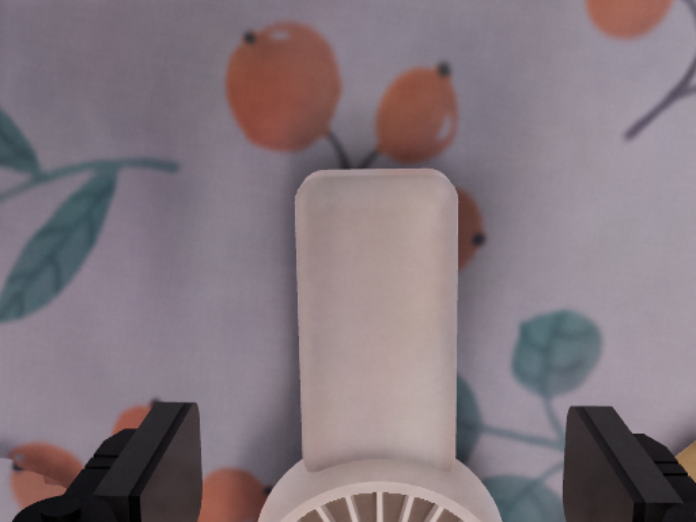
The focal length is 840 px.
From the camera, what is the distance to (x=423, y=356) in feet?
0.603

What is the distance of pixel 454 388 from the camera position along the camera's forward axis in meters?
0.189

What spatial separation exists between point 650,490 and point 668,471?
0.053ft

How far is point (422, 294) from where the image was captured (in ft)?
0.593

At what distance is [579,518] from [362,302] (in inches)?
2.54

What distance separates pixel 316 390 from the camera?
186 mm

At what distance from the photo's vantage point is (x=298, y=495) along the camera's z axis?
185 mm

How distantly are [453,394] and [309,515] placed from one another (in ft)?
0.138

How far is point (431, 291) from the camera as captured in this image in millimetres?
181

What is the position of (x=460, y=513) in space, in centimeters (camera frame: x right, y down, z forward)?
(2.4, 5.5, 18.2)

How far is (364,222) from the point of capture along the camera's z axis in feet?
0.583

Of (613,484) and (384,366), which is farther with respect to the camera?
(384,366)

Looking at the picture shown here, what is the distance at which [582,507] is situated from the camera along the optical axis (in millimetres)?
138

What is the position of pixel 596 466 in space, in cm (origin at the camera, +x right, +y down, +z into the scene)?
(3.8, 3.2, 13.0)
